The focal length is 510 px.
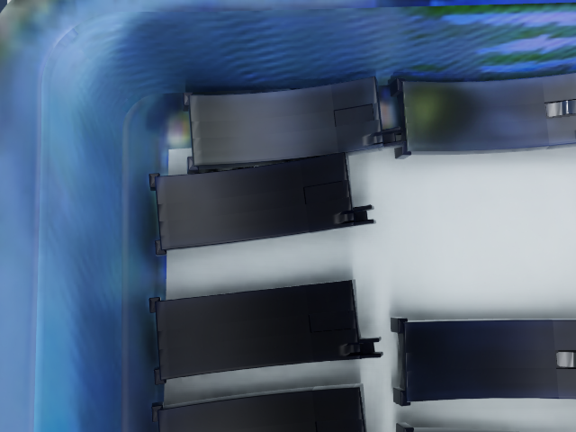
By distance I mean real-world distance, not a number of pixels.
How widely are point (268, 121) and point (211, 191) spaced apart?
0.024m

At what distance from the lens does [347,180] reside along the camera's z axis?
0.129 metres

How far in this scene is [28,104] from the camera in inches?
4.28

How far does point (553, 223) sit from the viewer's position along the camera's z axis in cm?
13.7

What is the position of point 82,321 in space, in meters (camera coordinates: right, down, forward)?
(-0.048, 0.024, 0.119)

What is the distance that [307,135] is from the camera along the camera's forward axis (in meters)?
0.135

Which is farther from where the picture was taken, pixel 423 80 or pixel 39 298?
pixel 423 80

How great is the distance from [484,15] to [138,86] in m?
0.090

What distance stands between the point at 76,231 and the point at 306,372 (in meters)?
0.067

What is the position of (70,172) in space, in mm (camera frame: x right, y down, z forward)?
(-50, -10, 118)

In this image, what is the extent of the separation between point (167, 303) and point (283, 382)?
36 millimetres

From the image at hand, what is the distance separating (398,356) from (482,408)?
0.025 meters

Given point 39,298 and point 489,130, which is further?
point 489,130

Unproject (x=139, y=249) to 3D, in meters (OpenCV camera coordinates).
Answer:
(-0.040, 0.009, 0.139)

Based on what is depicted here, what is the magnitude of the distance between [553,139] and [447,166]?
0.091 ft

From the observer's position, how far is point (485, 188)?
13.9cm

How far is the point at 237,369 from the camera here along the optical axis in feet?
0.420

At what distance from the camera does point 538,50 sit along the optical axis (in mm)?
130

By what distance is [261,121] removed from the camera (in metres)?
0.136

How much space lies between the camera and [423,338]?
0.127 m
